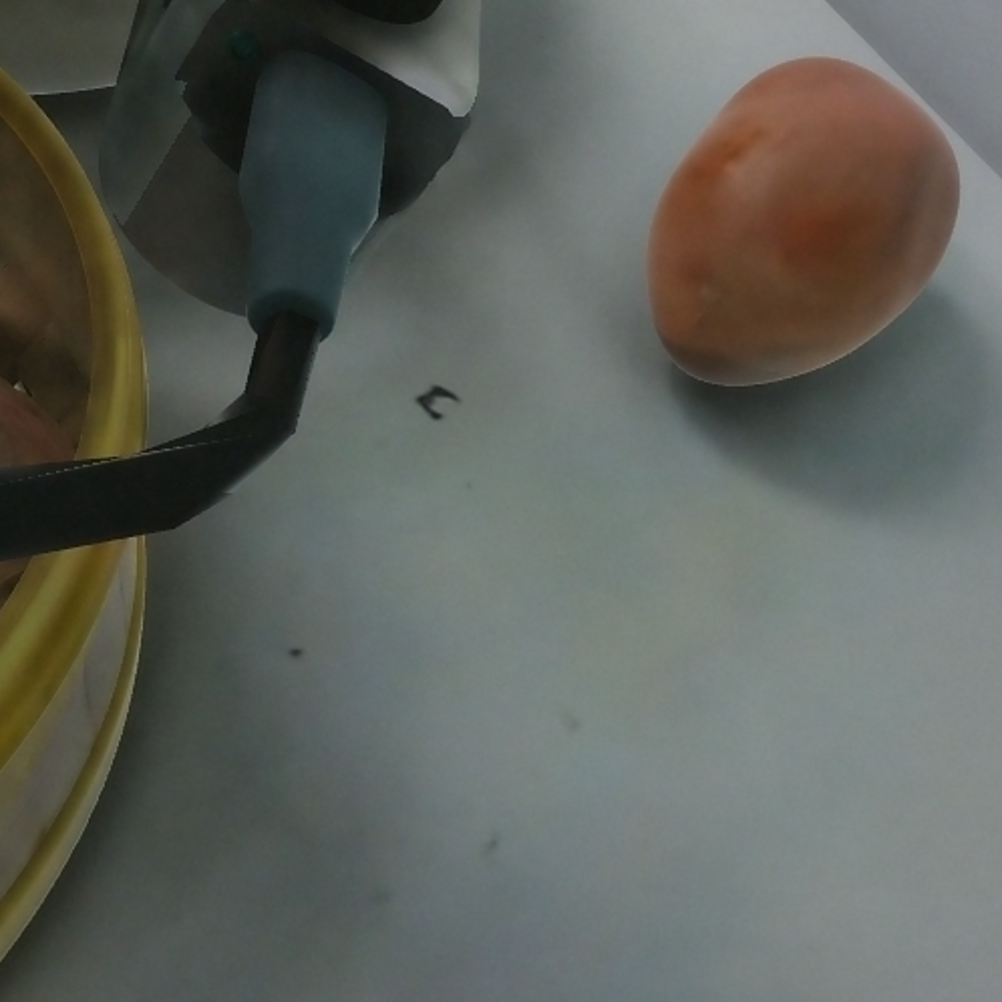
Query: What's the grasp width for the potato, in inches?
Result: 3 inches
Query: If I'm looking through this camera, how far away is the potato, in inches?
Result: 10 inches
